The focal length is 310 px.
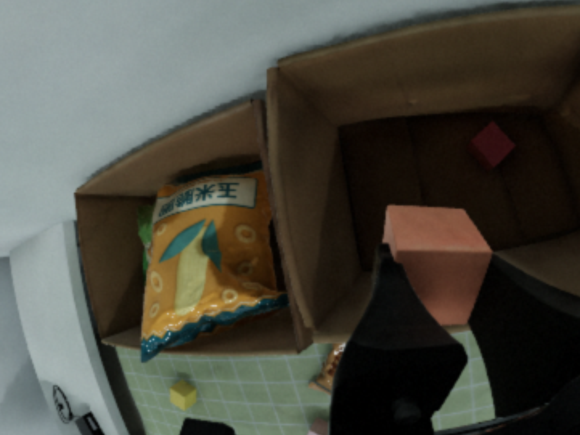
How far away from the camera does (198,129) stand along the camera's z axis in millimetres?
268

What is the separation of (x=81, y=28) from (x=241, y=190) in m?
0.230

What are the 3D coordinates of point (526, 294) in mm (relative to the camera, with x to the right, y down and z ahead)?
(67, 22, 68)

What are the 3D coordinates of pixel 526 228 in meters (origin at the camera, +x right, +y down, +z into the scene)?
(0.257, 0.011, 0.268)

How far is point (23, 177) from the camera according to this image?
284 mm

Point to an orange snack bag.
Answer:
(220, 257)

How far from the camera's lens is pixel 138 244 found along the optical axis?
446 mm

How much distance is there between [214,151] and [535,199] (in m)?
0.366

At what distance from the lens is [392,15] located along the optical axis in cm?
16.3

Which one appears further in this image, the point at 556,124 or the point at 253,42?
the point at 556,124

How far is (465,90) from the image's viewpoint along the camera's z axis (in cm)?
24.2

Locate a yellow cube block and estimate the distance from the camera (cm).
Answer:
[180,395], 43.9 cm

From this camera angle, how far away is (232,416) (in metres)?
0.440

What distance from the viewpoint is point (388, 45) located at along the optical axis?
0.176 meters

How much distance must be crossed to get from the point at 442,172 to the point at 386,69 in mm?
151

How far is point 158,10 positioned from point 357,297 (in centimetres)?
25.0

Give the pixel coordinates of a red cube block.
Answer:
(487,142)

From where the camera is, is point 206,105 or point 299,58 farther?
point 206,105

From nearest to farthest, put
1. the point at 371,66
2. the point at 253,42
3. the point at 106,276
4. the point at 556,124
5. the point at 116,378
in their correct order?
the point at 253,42, the point at 371,66, the point at 556,124, the point at 106,276, the point at 116,378

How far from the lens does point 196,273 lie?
269mm
